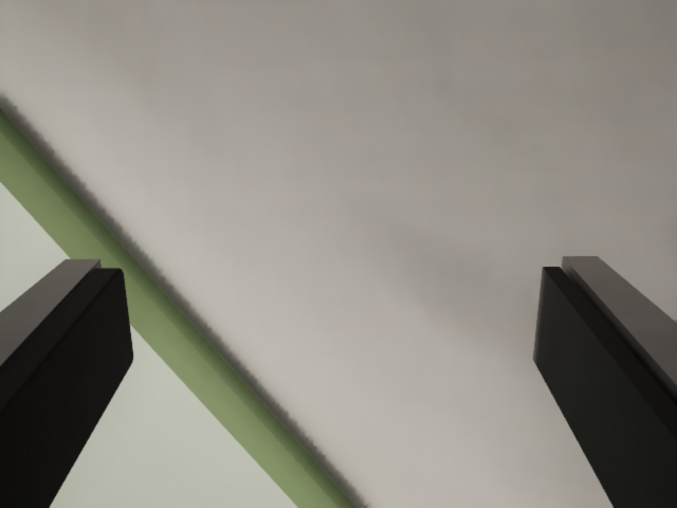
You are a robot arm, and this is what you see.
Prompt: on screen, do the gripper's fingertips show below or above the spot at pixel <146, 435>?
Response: The gripper's fingertips appear above the spot at pixel <146, 435> in the camera image.

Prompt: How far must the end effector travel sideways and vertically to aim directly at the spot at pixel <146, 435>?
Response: Slide 3.8 cm left and 4.8 cm down.

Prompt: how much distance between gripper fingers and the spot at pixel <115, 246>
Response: It's 6.9 cm.

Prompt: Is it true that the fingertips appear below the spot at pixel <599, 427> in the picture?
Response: No.

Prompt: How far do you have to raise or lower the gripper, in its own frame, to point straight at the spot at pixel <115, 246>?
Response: Move 1.0 cm down.

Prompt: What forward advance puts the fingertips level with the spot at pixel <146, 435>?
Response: About 4.4 cm along the axis.

